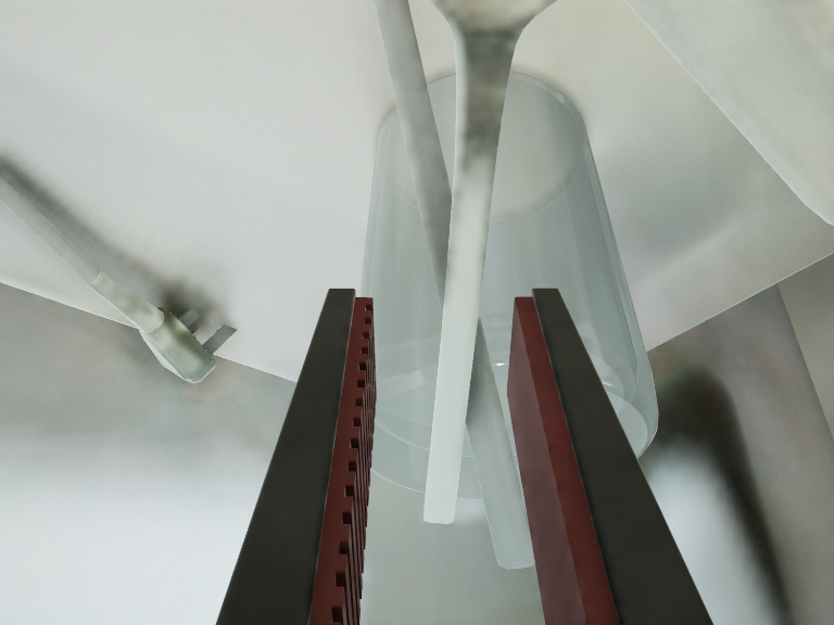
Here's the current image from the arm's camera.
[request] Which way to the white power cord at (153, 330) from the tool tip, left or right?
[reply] Left
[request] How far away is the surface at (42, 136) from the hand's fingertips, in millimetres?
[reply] 186 mm
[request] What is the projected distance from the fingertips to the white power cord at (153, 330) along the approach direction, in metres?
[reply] 0.153 m
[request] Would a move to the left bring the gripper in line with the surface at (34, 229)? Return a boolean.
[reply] True
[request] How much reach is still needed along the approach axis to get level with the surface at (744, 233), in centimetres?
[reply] 15.2 cm
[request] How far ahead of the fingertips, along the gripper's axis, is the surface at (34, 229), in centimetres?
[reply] 13.8 cm
